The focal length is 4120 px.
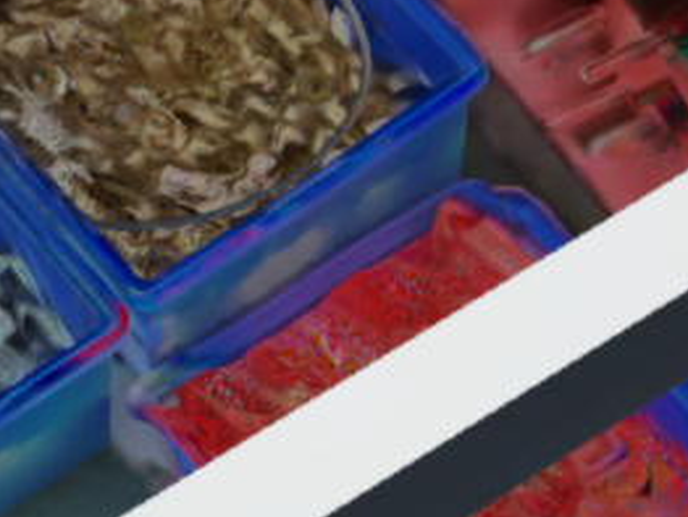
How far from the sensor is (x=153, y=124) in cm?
114.0

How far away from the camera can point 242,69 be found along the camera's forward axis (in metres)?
1.146

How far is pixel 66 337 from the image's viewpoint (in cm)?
110.3

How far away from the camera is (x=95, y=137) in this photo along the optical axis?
3.729 feet

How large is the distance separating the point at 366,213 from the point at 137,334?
73 millimetres

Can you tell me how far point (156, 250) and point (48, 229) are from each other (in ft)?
0.122

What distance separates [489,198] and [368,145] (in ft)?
0.115

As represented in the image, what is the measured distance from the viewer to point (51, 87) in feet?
3.725

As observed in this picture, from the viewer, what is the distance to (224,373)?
108.1cm

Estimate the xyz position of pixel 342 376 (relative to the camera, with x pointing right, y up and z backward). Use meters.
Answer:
(0.000, -0.031, -1.093)

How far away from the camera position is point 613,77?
116.0cm

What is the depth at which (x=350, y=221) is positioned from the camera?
1.123 meters

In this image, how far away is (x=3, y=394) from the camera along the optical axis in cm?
105.8

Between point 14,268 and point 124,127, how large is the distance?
62 mm

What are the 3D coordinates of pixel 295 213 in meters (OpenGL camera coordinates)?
(-0.013, 0.012, -1.085)

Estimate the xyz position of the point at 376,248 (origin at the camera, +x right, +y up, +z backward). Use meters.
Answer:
(0.009, 0.003, -1.104)
